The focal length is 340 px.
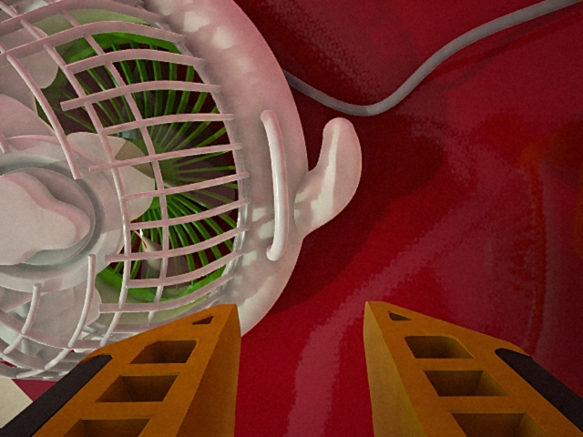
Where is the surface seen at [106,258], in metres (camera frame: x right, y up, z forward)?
(-0.066, -0.014, 0.120)

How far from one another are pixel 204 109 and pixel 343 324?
183 mm

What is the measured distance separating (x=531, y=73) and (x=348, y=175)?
11.9cm

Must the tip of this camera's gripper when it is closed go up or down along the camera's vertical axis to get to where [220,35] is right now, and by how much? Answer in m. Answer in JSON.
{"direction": "up", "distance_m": 0.112}

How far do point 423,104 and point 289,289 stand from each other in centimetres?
15.4

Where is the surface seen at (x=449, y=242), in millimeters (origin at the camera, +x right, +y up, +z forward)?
(101, -15, 216)

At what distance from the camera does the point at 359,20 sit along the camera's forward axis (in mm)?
200

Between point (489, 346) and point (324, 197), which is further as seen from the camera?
point (324, 197)

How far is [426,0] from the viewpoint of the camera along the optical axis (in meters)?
0.189

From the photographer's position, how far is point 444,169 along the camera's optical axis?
0.679ft

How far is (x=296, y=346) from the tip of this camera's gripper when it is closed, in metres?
0.181

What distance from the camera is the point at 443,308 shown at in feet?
0.744

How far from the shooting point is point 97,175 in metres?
0.117

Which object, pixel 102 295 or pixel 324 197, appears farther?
pixel 102 295

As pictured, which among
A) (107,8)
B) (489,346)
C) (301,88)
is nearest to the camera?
(489,346)

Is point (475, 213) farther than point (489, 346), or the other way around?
point (475, 213)

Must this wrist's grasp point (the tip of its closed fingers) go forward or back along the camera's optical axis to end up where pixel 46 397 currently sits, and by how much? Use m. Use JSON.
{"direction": "back", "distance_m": 0.042}

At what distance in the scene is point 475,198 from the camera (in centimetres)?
20.6

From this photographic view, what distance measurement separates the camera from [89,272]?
119mm

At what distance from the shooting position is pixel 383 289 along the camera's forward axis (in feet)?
0.768

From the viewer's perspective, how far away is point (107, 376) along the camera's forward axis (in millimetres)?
60

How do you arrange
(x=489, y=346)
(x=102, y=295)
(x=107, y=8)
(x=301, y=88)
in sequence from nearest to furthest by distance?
1. (x=489, y=346)
2. (x=107, y=8)
3. (x=301, y=88)
4. (x=102, y=295)

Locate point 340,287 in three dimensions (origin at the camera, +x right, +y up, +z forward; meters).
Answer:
(0.035, -0.049, 0.242)

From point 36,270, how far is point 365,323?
0.378 ft

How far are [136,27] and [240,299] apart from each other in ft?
0.449

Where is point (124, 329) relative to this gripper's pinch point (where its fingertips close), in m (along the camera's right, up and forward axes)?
(-0.071, -0.018, 0.042)

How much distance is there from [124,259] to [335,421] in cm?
22.7
